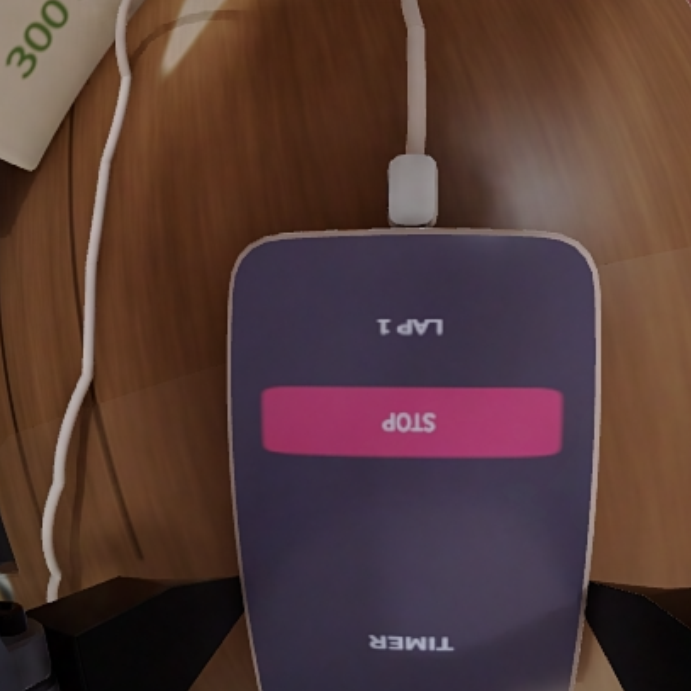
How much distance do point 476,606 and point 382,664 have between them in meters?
0.03

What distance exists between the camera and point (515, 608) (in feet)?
0.27

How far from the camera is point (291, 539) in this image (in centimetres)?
9.1

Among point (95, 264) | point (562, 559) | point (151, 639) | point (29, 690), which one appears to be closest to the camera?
point (29, 690)

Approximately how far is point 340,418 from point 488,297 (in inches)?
1.42

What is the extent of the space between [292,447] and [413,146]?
0.219 ft

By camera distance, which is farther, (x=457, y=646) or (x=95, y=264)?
(x=95, y=264)

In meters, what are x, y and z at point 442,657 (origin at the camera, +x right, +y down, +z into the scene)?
(0.018, 0.066, 0.084)

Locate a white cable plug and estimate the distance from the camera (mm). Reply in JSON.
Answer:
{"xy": [420, 174], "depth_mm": 92}

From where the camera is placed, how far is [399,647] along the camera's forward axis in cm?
8.6

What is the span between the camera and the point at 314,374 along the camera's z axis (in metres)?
0.09

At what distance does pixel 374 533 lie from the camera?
8.8cm

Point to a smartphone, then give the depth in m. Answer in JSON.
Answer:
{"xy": [365, 418], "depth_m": 0.089}

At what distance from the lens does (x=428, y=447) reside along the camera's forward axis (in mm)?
87

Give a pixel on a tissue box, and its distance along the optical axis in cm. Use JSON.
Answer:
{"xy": [17, 89], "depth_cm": 12.7}

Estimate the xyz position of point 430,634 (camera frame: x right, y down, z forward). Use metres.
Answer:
(0.015, 0.060, 0.085)

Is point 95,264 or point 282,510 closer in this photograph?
point 282,510

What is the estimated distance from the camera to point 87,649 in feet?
0.15

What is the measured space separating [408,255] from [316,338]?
2.4 cm

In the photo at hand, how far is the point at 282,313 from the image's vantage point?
0.09 metres
